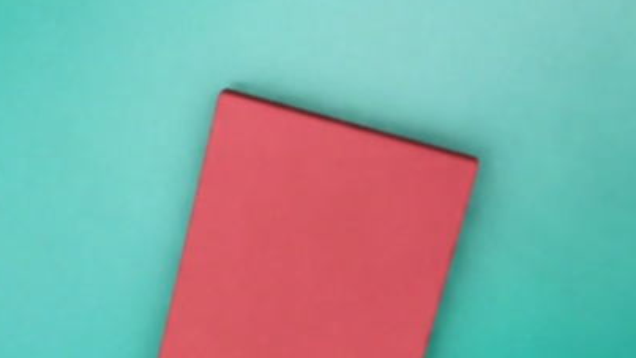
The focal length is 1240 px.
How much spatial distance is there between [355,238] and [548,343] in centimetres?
3.4

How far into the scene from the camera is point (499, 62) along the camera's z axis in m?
0.182

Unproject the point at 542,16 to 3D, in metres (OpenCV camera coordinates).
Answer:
(0.032, -0.024, 0.180)

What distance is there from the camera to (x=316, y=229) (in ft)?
0.616

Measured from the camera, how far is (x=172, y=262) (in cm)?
19.8

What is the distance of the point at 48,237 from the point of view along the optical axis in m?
0.200

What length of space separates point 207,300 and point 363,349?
2.5 centimetres

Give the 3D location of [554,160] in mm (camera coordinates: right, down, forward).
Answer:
(35, -3, 184)

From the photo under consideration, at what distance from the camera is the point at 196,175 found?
193mm

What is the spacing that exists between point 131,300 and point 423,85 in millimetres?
59

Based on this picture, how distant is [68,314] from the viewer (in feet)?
0.664

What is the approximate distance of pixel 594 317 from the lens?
189 millimetres

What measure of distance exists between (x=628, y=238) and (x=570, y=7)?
0.117 feet

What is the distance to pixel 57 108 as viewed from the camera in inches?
7.64

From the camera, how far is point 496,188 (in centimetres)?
18.7

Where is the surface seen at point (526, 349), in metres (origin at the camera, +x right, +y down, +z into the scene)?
(0.032, 0.026, 0.192)

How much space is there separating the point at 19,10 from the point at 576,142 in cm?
8.7
